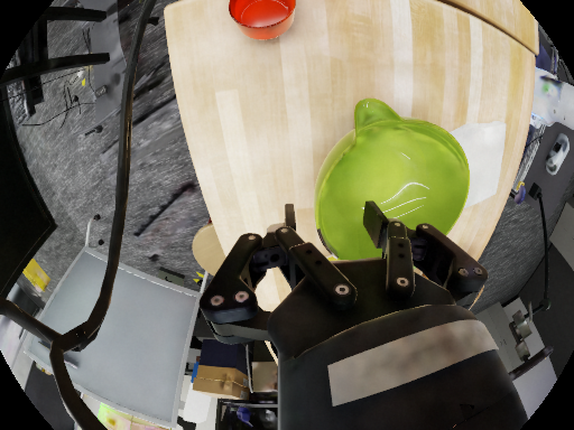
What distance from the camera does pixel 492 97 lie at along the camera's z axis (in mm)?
192

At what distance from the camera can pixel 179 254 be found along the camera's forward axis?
172.5 centimetres

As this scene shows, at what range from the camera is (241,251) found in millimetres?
109

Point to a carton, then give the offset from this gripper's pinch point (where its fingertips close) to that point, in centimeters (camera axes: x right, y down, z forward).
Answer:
(223,374), offset (-47.8, 112.1, 102.5)

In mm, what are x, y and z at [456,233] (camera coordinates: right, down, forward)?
(343, 37, 347)

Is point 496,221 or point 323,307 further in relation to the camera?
point 496,221

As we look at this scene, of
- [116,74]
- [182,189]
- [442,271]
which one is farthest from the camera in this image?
[182,189]

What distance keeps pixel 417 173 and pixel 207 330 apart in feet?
5.81

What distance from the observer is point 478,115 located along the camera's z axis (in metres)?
0.21

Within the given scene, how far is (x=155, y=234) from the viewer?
1589 mm

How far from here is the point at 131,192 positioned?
134.8 centimetres

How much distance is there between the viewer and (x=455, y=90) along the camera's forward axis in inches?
7.79

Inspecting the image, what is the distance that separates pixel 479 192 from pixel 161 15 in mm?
1543

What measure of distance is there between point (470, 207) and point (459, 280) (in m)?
0.36

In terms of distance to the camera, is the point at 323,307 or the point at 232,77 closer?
the point at 323,307

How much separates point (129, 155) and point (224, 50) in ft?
0.58

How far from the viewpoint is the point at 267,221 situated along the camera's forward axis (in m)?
0.32

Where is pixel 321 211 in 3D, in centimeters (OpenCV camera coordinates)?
(4.0, -0.5, 25.2)
